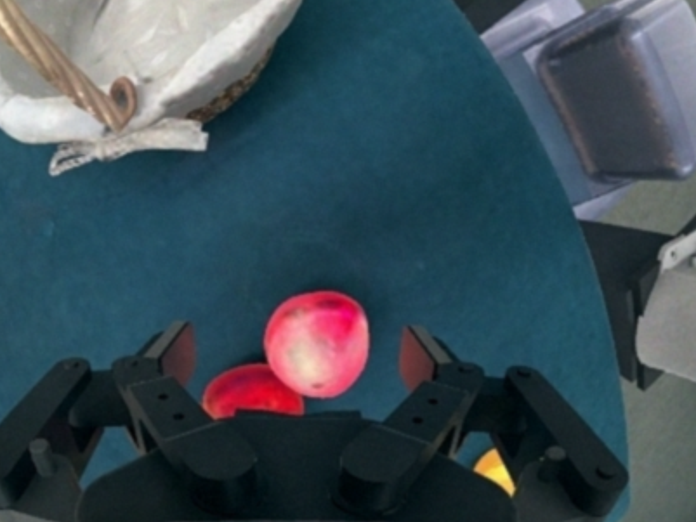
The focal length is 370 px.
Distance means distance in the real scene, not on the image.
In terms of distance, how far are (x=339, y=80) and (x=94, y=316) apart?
0.930ft

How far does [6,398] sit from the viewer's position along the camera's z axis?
266mm

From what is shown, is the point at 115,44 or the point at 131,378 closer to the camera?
the point at 131,378

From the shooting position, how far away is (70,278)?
0.255m

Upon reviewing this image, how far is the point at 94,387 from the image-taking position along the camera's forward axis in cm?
8.4

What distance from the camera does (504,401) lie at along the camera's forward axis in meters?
0.100

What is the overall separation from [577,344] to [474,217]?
0.628 feet

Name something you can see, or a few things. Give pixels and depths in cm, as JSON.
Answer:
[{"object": "basket", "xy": [131, 52], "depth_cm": 22.0}, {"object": "pink peach", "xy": [321, 347], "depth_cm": 22.1}]

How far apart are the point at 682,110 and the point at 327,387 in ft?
1.537

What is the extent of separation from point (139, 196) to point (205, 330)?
0.393ft

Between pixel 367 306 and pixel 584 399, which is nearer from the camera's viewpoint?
pixel 367 306

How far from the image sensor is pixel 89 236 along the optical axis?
25.2 cm

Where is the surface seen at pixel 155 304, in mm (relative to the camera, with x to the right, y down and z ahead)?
(-155, 37, 270)

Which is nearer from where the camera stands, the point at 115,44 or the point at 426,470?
the point at 426,470

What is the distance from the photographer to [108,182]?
246mm

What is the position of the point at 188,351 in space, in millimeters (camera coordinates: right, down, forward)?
(-61, 35, 130)

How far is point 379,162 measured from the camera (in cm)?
27.2

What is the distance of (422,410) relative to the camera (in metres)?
0.077
